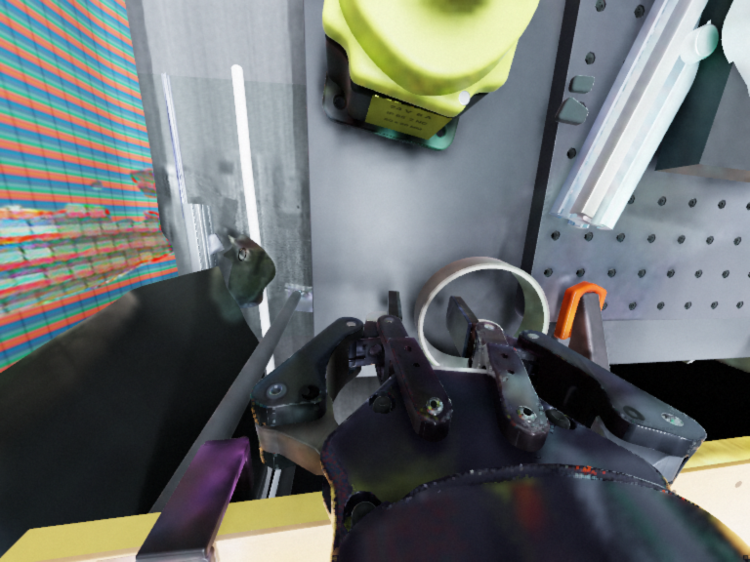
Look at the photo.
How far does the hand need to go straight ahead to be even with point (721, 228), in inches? Something like 1.6 in.
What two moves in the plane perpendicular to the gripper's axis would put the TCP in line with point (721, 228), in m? To center point (721, 228) on the tool axis, the gripper moves 0.222 m to the right and 0.046 m up.
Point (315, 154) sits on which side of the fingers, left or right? Left for point (315, 154).
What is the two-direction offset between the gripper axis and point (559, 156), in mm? Go 83 mm to the right and 93 mm up.
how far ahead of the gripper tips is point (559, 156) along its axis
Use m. Close to 0.025 m.
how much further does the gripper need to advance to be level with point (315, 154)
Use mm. 13 mm more.
